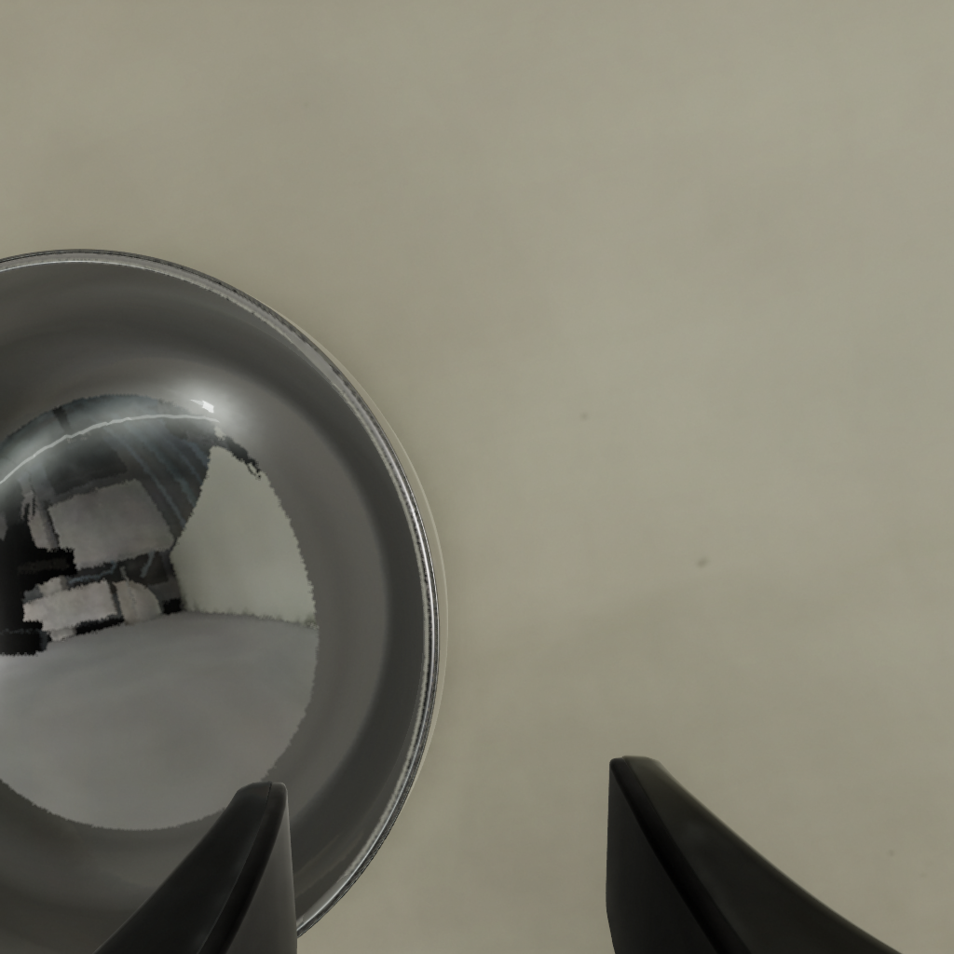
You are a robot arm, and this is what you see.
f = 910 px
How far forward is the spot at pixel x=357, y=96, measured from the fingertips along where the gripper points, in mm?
approx. 139 millimetres
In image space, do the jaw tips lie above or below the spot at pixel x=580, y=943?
above
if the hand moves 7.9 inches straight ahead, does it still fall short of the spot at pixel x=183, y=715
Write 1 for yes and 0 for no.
0
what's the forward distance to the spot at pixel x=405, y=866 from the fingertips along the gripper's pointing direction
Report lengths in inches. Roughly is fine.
approx. 3 inches
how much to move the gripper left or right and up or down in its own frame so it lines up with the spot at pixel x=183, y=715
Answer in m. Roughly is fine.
0.06 metres to the left / 0.04 metres down
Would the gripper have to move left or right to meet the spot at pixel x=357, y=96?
left
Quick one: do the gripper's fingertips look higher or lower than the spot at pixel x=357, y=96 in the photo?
lower
